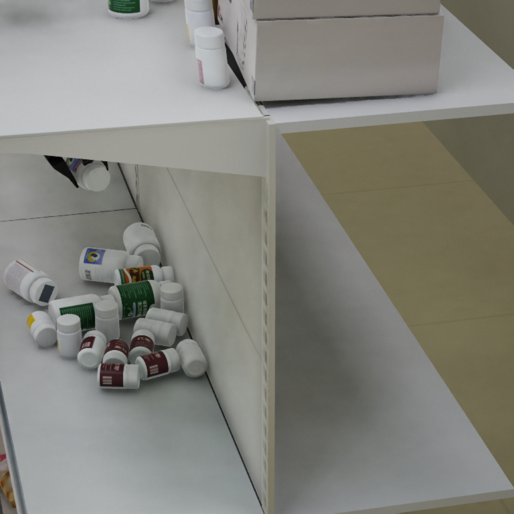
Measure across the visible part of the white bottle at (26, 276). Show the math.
True size: about 4.7 cm
Edge pixels: (16, 292), (33, 265)
Apparent size = sqrt((33 - 16)^2 + (292 - 265)^2) = 32 px
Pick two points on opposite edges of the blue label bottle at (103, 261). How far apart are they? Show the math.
True size: about 4.9 cm
Edge pixels: (101, 281), (105, 249)
Apparent size = sqrt((105 - 101)^2 + (281 - 249)^2) = 32 px
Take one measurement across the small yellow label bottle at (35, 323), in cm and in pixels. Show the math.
True size: about 3.3 cm
Edge pixels: (28, 327), (49, 317)
Apparent size = sqrt((49 - 28)^2 + (327 - 317)^2) = 23 px
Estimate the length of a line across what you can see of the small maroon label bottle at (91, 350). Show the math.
True size: about 5.0 cm
Edge pixels: (86, 368), (96, 335)
Apparent size = sqrt((96 - 86)^2 + (368 - 335)^2) = 34 px
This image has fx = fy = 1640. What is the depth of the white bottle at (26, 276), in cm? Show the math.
Distance = focal length * true size / apparent size = 1640 * 4.7 / 32 = 240.9 cm
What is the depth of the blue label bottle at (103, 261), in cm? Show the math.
Distance = focal length * true size / apparent size = 1640 * 4.9 / 32 = 251.1 cm
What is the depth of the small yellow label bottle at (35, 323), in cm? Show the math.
Distance = focal length * true size / apparent size = 1640 * 3.3 / 23 = 235.3 cm
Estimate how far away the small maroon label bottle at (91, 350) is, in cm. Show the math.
Distance = focal length * true size / apparent size = 1640 * 5.0 / 34 = 241.2 cm
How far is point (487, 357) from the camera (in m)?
3.824
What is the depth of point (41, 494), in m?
1.956
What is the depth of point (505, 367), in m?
3.779
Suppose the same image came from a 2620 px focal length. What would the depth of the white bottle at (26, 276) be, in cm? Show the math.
Distance = focal length * true size / apparent size = 2620 * 4.7 / 32 = 384.8 cm
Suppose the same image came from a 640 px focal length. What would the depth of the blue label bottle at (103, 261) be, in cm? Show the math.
Distance = focal length * true size / apparent size = 640 * 4.9 / 32 = 98.0 cm
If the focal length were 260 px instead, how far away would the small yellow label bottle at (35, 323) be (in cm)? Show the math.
Distance = focal length * true size / apparent size = 260 * 3.3 / 23 = 37.3 cm
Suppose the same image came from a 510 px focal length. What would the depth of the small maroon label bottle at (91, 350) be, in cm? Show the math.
Distance = focal length * true size / apparent size = 510 * 5.0 / 34 = 75.0 cm
